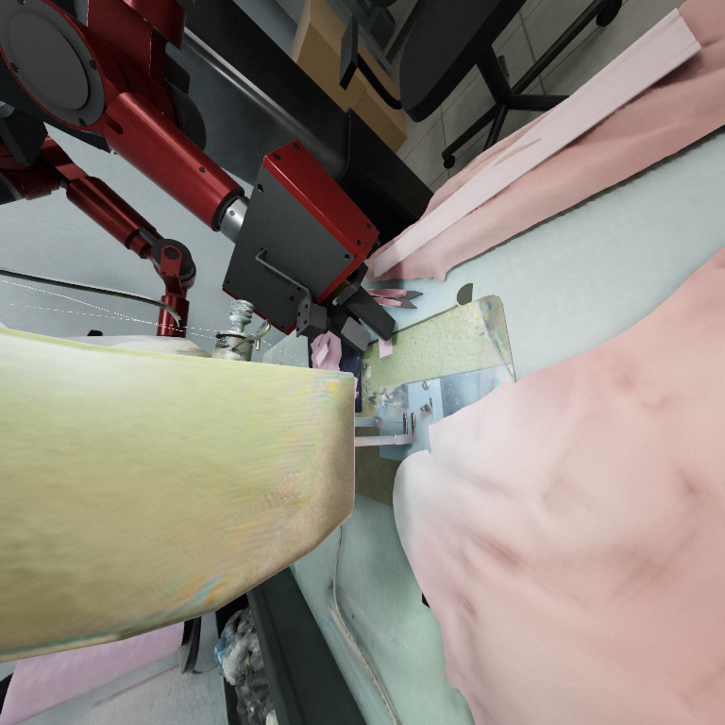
What's the distance to the pink handled thread snips at (396, 294) from the camera position? Answer in inches. A rough figure will do. Leave out the unit. Answer: 10
Now find how far the pink handled thread snips at (396, 294) is from the pink fabric strip at (651, 53). Answer in inches. A rough figure will do. Leave out the unit. Answer: 8
The pink fabric strip at (651, 53) or the thin cord at (388, 706): which one is farther away from the camera? Answer: thin cord
The sewing machine slide plate at (458, 397) and the metal thread stand at (187, 662): which is further from the camera? Answer: metal thread stand
Could you estimate how far the surface at (582, 656) is from the camera? Answer in inches. A rough figure will do. Leave out the unit. Answer: 4
Give me the difference in range between the surface at (122, 697) and the surface at (603, 628), the first being farther. Answer in inches. A rough figure will do. Leave out the unit. Answer: 10
How far back from the lens is the surface at (451, 60)? Answer in inches. A rough figure will do. Leave out the unit. Answer: 26
